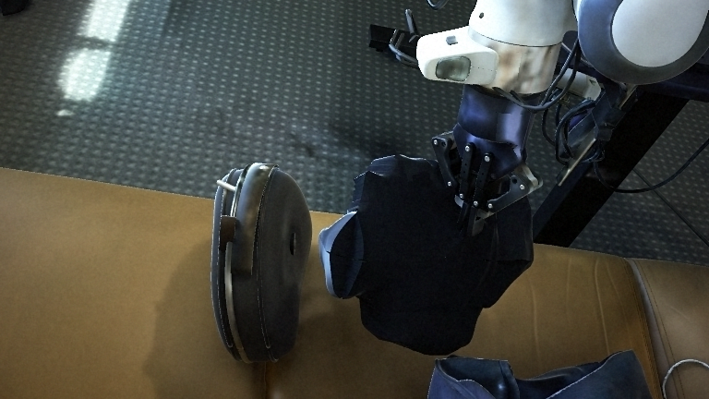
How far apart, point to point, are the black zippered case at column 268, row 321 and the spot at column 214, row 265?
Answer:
3.4 inches.
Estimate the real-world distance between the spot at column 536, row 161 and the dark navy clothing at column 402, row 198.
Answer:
49.2 inches.
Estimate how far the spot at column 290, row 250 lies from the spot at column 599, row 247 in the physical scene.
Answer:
45.9 inches.
